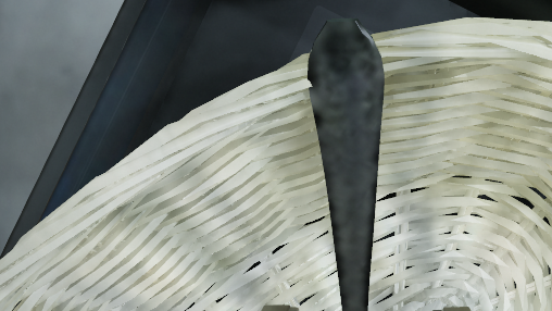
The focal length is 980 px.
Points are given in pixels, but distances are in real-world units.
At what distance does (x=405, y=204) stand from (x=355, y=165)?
50 millimetres

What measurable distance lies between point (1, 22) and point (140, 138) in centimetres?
90.2

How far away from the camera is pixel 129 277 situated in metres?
0.237

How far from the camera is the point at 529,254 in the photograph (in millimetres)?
255

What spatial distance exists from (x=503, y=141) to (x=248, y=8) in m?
0.077

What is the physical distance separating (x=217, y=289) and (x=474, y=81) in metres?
0.090

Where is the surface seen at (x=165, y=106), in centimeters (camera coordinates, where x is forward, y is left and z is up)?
(26.5, 2.9, 1.3)

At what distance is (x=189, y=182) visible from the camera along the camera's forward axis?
0.218m

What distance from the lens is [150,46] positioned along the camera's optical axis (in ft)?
0.820

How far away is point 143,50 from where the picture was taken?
0.250m

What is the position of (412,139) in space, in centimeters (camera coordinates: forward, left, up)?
(23.6, -3.3, 0.4)

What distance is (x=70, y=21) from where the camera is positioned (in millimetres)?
1105

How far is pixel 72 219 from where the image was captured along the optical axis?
210mm

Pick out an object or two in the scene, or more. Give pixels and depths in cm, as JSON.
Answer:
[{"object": "black utensil", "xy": [330, 73], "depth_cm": 20.1}, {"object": "beige woven basket", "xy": [429, 108], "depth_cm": 22.1}]

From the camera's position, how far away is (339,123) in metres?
0.206
